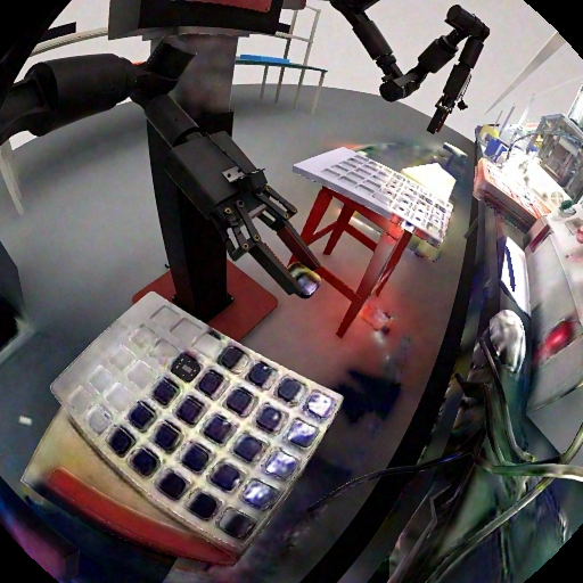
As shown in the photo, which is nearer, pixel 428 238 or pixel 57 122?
pixel 57 122

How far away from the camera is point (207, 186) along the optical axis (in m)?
0.261

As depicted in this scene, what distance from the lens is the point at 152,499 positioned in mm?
288

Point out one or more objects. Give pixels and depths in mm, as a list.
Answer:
- crumpled ball (510, 328): 153 mm
- red stool (388, 240): 718 mm
- grey tray (355, 183): 743 mm
- bent hose (432, 464): 131 mm

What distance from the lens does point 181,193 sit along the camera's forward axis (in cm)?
51.1

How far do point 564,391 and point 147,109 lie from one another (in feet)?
1.707

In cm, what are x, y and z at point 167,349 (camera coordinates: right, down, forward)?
(-24.8, 11.5, 46.5)

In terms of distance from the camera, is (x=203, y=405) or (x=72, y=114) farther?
(x=203, y=405)

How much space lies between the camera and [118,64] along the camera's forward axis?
0.141 metres

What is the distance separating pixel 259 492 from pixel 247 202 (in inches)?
16.86

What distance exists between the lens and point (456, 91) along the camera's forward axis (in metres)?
0.407

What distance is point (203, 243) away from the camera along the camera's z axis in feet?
2.240

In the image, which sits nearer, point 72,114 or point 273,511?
point 72,114

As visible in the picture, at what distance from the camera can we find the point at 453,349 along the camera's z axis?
980 mm

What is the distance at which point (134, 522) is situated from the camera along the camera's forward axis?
9.50 inches

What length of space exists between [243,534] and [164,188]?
0.724 m

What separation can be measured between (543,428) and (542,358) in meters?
0.059

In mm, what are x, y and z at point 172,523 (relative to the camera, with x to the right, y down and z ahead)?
(-198, 385, 269)
